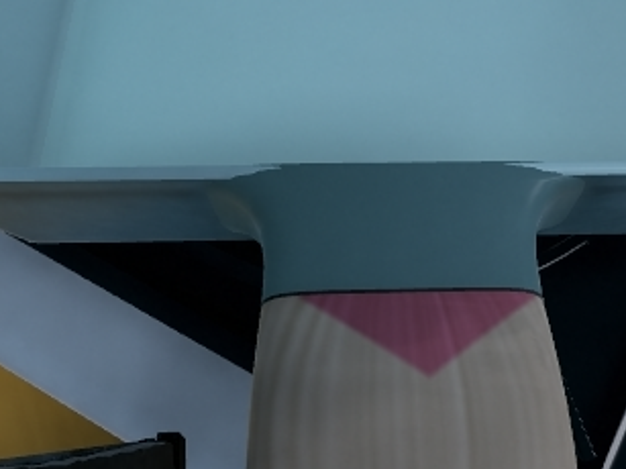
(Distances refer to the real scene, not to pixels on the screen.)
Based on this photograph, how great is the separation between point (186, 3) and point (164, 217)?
0.065m

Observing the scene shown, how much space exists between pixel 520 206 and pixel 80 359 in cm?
10.9

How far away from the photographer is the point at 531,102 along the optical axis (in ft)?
0.423

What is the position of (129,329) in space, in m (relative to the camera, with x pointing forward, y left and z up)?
(0.149, 0.041, -0.022)

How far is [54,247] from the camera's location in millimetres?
155

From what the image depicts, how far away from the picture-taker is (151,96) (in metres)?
0.138

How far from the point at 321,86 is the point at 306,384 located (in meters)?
0.085

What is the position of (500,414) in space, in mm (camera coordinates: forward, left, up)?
(60, -19, -18)

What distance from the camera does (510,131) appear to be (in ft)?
0.416

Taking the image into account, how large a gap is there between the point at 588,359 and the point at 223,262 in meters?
0.091

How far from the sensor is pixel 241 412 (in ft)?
0.456

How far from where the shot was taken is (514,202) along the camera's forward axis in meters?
0.083

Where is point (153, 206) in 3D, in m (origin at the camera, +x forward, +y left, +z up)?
(0.103, 0.025, 0.004)

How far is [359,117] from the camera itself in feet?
0.432

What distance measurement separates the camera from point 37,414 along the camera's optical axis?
225mm

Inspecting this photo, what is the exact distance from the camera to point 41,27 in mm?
138
